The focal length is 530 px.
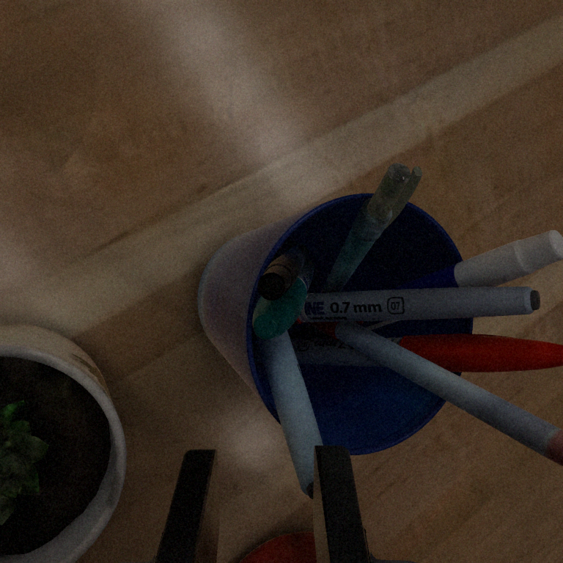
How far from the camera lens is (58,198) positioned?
210mm

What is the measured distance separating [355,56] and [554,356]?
177mm

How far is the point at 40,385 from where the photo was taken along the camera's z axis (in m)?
0.179

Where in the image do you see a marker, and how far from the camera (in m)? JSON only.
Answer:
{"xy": [449, 299], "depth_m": 0.158}

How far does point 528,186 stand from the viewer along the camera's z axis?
31.1 centimetres

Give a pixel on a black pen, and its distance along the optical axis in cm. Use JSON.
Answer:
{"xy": [286, 273], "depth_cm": 10.8}

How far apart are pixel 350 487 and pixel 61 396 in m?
0.123

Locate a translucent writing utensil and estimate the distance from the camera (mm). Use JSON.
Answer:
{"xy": [388, 204], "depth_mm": 146}

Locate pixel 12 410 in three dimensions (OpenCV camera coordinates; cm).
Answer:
(-8.7, 4.2, 17.0)

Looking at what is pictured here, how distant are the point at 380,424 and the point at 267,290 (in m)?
0.101

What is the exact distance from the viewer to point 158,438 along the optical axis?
9.18 inches

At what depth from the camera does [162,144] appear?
225 millimetres

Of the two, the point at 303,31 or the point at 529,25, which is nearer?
the point at 303,31

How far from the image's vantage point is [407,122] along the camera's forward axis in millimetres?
274

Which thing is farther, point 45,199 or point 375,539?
point 375,539

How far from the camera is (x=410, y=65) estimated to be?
27.2 centimetres

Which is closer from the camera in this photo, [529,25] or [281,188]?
[281,188]

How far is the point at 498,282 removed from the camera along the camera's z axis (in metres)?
0.157

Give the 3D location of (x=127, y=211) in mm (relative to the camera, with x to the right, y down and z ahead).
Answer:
(-65, -29, 221)

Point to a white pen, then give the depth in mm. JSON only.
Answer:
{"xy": [492, 408], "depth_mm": 144}

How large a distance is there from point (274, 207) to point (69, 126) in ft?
0.308
